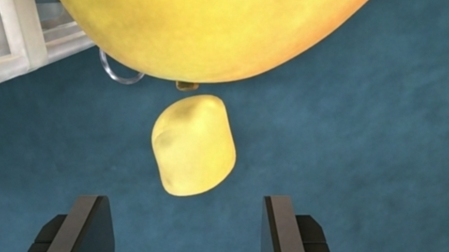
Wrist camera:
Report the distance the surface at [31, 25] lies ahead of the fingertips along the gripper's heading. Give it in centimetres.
3.7 cm.
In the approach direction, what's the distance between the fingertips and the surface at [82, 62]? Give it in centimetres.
10.2 cm.
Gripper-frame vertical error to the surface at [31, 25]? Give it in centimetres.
Up 4.7 cm.
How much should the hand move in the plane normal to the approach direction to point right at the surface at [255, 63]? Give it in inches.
Right 0.7 in, up 1.7 in.
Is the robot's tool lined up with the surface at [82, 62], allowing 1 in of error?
No.
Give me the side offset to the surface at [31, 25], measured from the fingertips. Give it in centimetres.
Left 4.6 cm.
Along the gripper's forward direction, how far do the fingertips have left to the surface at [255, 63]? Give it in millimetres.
16 mm.
